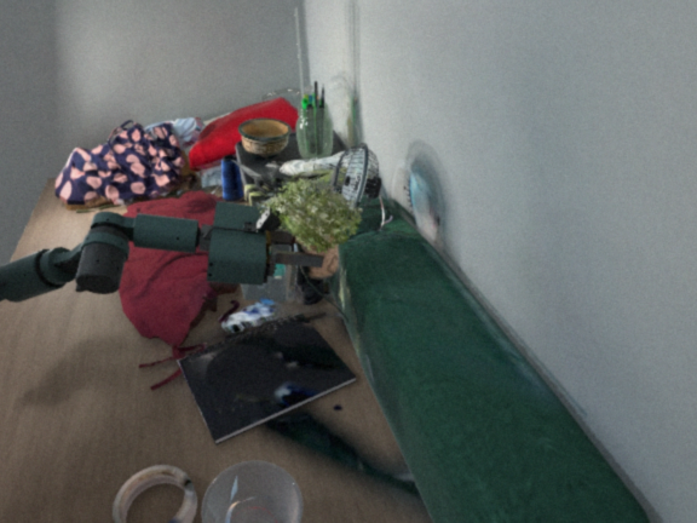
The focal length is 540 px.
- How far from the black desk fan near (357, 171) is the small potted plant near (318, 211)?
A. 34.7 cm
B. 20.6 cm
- B. 20.6 cm
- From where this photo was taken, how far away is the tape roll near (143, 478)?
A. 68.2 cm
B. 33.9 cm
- A. 68.2 cm
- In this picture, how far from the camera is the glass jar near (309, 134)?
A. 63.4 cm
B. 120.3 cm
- B. 120.3 cm
